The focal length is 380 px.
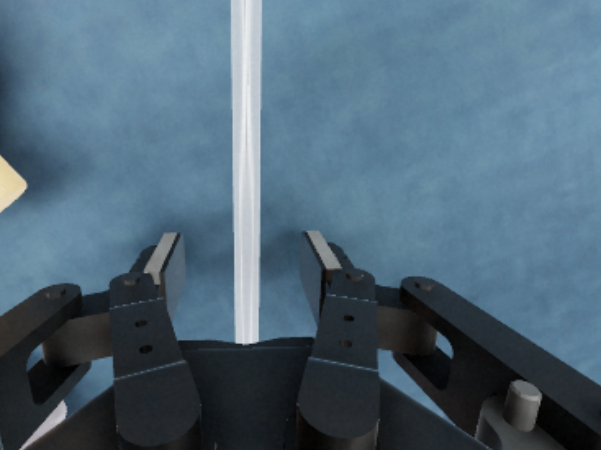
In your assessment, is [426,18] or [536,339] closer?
[426,18]

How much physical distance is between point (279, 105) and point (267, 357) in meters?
0.100

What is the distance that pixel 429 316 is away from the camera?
102 millimetres

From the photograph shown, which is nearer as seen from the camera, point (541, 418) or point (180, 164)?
point (541, 418)

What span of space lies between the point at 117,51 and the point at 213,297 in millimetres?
108

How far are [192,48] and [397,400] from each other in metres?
0.129

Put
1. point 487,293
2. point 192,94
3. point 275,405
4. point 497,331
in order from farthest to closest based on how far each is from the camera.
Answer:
point 487,293
point 192,94
point 497,331
point 275,405

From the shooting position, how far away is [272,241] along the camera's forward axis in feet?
0.544

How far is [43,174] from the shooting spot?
0.461 ft

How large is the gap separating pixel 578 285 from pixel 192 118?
0.641ft

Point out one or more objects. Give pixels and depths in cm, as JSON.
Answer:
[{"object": "clear straw", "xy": [249, 130], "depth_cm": 13.8}]

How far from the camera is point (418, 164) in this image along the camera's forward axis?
164 millimetres

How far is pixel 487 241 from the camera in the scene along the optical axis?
18.2cm

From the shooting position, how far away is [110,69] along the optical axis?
132mm

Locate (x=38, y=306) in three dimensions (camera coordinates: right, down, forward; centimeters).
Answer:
(-6.6, 2.0, 8.9)

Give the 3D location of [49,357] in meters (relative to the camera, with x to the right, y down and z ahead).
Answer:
(-0.067, 0.035, 0.096)

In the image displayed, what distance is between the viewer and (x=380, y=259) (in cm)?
17.7

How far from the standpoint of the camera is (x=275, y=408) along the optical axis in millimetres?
68
